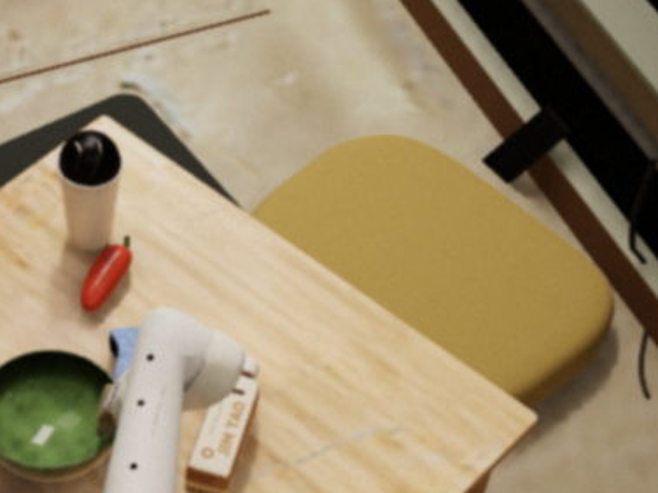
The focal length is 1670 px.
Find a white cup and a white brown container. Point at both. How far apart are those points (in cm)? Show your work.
White cup: at (83, 229), depth ≈ 232.5 cm
White brown container: at (214, 469), depth ≈ 208.3 cm
Gap in the image plane ≈ 37.3 cm
Depth gap = 232.5 − 208.3 = 24.2 cm
Total distance = √(gap in the image plane² + depth gap²) = √(37.3² + 24.2²) = 44.5 cm
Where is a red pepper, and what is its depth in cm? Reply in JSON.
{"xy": [91, 291], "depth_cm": 227.6}
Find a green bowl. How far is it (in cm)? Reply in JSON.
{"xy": [34, 423], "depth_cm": 217.0}
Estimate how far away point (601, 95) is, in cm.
281.5
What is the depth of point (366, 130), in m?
3.171
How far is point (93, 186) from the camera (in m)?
2.240
